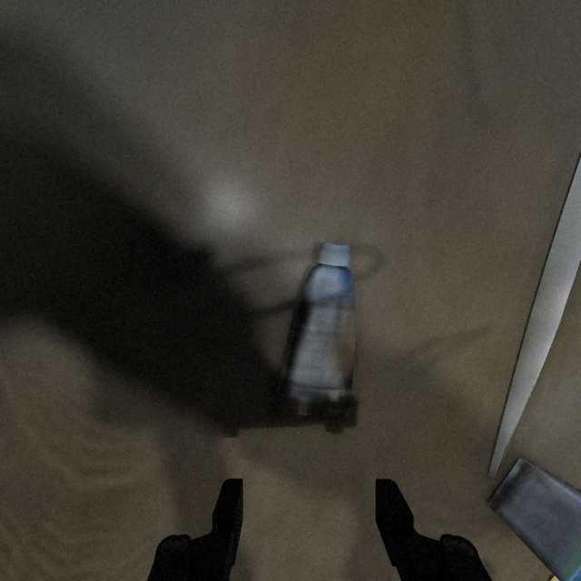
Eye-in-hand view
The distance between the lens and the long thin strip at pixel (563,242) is 14.5 cm.
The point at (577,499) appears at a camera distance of 14.0 cm.
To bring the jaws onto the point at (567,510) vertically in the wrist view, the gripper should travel 3.1 cm down.
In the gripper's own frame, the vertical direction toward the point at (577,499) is down.
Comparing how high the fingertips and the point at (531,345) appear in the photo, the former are lower.
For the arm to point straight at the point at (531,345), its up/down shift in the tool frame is 5.5 cm up.
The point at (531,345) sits 15.3 cm from the camera.
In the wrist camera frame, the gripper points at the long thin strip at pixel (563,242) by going up.
